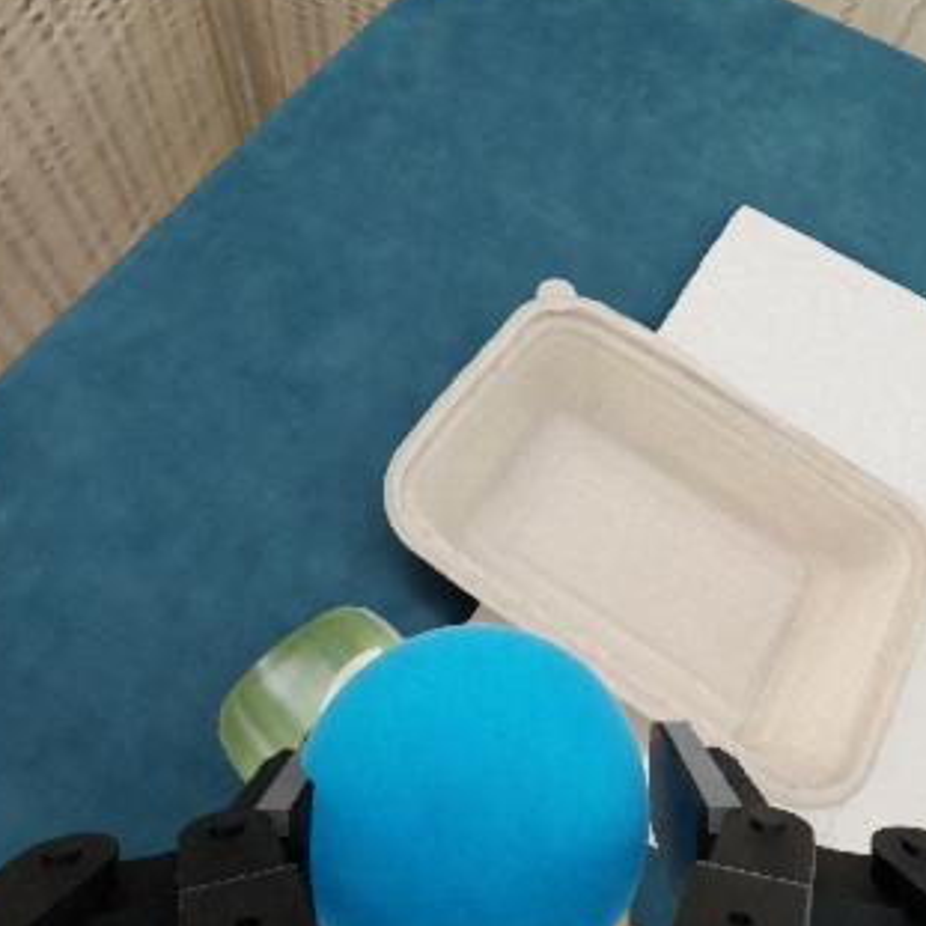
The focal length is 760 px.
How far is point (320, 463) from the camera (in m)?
0.314
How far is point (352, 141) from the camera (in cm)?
39.0
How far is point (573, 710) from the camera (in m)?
0.120
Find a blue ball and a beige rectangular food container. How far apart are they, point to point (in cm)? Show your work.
Blue ball: pixel (415, 793), depth ≈ 10.9 cm
Beige rectangular food container: pixel (528, 501), depth ≈ 30.9 cm
Difference across the image ≈ 3.9 cm
Depth difference = 30.9 − 10.9 = 20.0 cm
Total distance = √(difference across the image² + depth difference²) = √(3.9² + 20.0²) = 20.4 cm
